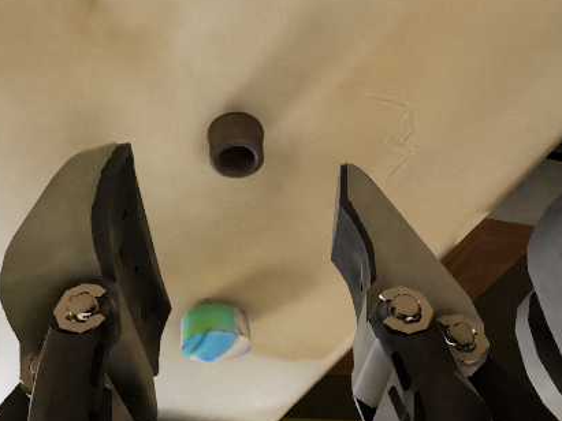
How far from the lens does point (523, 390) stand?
0.090 meters

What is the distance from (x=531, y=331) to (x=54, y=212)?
12.99 inches

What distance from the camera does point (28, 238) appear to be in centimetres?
7.9

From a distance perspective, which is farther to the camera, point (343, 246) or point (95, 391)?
point (343, 246)

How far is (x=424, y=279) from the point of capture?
9.8cm

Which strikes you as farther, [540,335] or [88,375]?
[540,335]

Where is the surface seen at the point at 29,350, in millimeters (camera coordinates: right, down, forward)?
(-45, 25, 85)

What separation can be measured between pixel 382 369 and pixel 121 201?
2.25 inches

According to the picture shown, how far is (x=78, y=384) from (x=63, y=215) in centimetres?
2.9

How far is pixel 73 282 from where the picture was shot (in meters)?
0.081

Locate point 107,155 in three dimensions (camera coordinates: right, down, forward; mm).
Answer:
(-33, -10, 91)

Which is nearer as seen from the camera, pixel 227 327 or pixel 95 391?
pixel 95 391

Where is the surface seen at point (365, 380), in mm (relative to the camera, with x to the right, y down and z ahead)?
(16, 33, 98)

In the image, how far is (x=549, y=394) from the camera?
1.045 ft

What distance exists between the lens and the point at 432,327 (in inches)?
3.29

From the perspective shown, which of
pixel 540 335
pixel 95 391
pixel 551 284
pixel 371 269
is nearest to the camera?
pixel 95 391

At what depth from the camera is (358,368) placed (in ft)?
0.325

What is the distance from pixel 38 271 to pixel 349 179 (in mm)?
68

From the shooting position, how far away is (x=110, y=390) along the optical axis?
0.235 feet

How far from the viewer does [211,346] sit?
21.3 centimetres

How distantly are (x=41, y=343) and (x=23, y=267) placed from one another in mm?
17

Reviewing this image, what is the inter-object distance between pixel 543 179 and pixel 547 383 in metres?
0.316

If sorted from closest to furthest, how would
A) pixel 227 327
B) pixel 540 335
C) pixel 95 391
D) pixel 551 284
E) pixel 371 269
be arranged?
pixel 95 391 → pixel 371 269 → pixel 227 327 → pixel 551 284 → pixel 540 335
